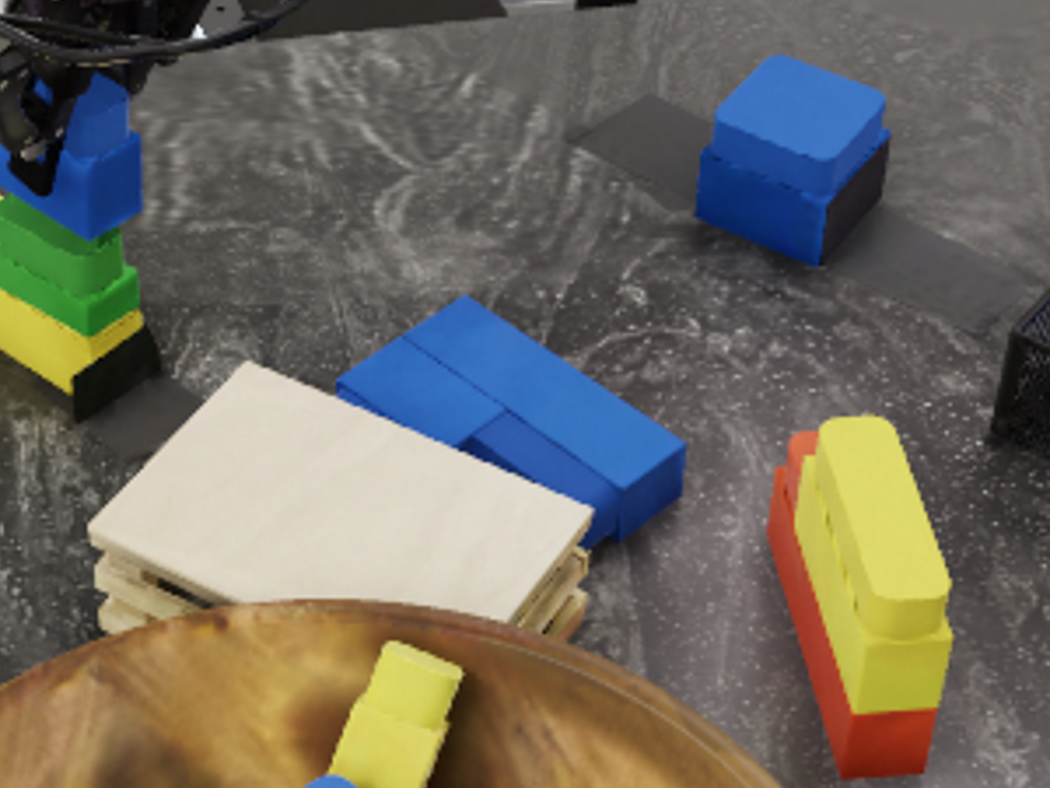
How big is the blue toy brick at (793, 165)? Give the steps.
True size ≈ 8.4 cm
Opposite edges: (764, 244), (829, 71)
Size in the image = √((829 − 764)² + (244 − 71)²) = 185 px
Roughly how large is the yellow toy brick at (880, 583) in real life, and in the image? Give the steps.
True size ≈ 10.9 cm
Opposite edges: (830, 421), (919, 706)
Size in the image = √((919 − 830)² + (706 − 421)²) = 299 px
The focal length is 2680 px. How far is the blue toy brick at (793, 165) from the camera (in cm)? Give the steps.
Distance = focal length × true size / size in the image = 2680 × 8.4 / 185 = 121.7 cm
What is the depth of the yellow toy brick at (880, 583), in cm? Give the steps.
Distance = focal length × true size / size in the image = 2680 × 10.9 / 299 = 97.7 cm
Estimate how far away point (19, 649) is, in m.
1.063
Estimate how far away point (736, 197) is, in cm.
121.4
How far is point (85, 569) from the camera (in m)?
1.094
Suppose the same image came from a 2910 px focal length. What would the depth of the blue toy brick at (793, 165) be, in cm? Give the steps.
Distance = focal length × true size / size in the image = 2910 × 8.4 / 185 = 132.1 cm
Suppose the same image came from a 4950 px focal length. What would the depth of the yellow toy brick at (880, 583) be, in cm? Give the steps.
Distance = focal length × true size / size in the image = 4950 × 10.9 / 299 = 180.5 cm
